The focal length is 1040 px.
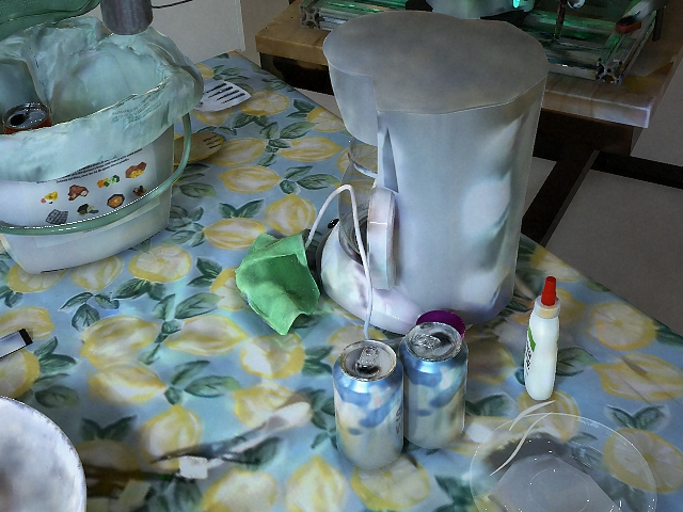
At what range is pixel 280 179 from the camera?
55.77 inches

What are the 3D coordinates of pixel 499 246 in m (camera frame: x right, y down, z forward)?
(0.167, -0.010, 1.093)

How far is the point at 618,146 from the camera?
1454 mm

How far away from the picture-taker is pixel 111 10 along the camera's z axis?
1.15m

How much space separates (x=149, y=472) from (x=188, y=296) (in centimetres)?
26.6

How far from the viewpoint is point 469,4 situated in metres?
1.50

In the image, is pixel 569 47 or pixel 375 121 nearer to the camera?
pixel 375 121

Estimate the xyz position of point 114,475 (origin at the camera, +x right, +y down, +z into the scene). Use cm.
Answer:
(-22.3, 21.6, 101.8)

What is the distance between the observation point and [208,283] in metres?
1.25

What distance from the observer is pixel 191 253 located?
1294 millimetres

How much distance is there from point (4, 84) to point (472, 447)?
27.45 inches

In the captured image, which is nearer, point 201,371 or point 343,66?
point 343,66

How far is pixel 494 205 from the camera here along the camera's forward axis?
41.25 inches

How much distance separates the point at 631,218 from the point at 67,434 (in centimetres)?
182.7

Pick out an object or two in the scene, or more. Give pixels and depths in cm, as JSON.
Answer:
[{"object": "coffee maker", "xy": [424, 67], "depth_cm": 100.0}, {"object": "soda can", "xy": [374, 428], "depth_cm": 96.8}, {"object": "green cloth", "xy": [286, 278], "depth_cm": 119.7}, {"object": "glue bottle", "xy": [541, 372], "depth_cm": 104.6}]

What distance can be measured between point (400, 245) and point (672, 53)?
65.2 cm

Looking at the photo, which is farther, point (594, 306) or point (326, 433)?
point (594, 306)

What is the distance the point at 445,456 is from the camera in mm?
1023
